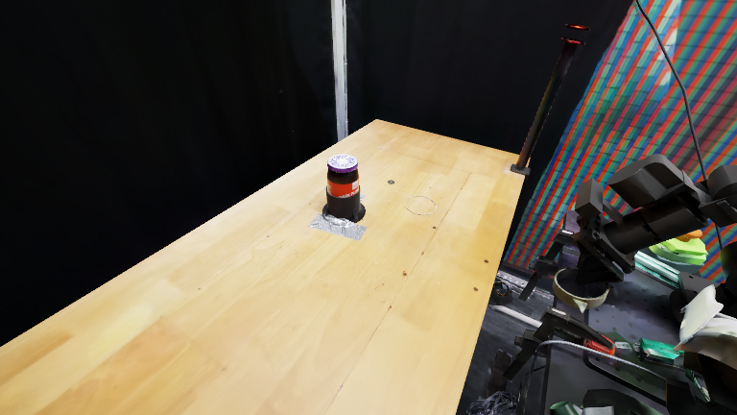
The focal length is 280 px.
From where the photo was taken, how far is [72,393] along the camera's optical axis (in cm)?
36.7

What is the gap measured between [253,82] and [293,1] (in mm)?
304

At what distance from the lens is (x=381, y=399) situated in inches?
14.75

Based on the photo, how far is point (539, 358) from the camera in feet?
4.176

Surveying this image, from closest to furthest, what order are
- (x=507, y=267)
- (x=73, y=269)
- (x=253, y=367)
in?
1. (x=253, y=367)
2. (x=73, y=269)
3. (x=507, y=267)

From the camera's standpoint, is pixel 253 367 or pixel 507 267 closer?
pixel 253 367

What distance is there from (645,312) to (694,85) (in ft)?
2.738

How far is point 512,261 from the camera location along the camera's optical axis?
1.465 meters

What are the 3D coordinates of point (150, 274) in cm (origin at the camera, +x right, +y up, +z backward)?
(-40.2, -12.3, -51.9)

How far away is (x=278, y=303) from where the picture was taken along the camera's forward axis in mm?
482

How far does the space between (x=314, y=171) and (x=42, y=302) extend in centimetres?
69.8

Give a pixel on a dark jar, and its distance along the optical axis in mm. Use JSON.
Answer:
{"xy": [334, 183], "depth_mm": 600}

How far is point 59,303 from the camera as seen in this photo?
26.78 inches

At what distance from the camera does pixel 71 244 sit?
658 millimetres

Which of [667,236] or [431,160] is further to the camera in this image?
[431,160]

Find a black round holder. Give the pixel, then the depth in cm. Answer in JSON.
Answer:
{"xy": [345, 210], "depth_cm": 63.7}

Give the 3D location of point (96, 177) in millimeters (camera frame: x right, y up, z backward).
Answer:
(-621, 69, -644)

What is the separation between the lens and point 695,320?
11.67 inches

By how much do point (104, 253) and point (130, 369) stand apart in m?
0.487
